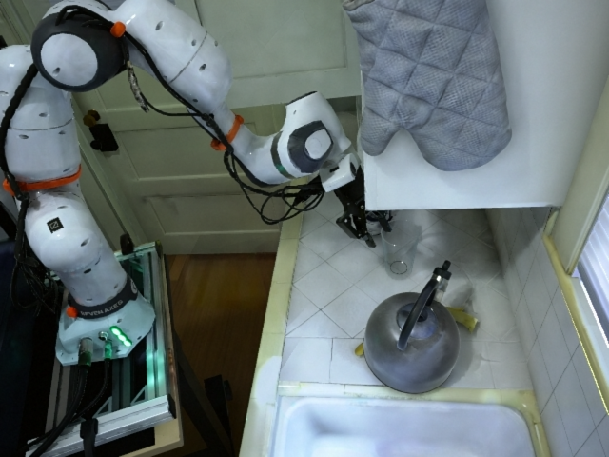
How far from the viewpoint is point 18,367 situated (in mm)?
988

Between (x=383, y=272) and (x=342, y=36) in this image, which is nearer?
(x=342, y=36)

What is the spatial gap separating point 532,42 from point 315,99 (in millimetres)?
394

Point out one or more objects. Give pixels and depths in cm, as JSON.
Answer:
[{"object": "grey oven mitt", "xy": [463, 96], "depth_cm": 59.1}, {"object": "kettle", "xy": [391, 366], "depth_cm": 87.0}, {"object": "clear drinking glass", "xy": [402, 230], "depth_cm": 110.0}]

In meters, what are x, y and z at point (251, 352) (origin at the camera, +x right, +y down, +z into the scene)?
(-0.238, 0.560, 2.073)

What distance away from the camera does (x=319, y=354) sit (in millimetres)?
1007

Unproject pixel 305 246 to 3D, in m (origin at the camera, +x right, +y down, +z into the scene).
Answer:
(0.004, 0.048, 1.247)

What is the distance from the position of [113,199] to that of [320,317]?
1.503 metres

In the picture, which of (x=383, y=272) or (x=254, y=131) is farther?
(x=254, y=131)

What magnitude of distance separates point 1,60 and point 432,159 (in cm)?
63.5

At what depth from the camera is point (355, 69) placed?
107.0cm

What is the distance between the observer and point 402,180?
75.8 cm

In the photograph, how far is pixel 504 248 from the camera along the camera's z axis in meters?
1.079

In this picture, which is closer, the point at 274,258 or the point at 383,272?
the point at 383,272

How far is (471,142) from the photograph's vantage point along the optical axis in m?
0.641

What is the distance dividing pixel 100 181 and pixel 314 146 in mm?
1570

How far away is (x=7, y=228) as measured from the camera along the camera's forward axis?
1.138 meters

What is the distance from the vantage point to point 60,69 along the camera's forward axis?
60.5cm
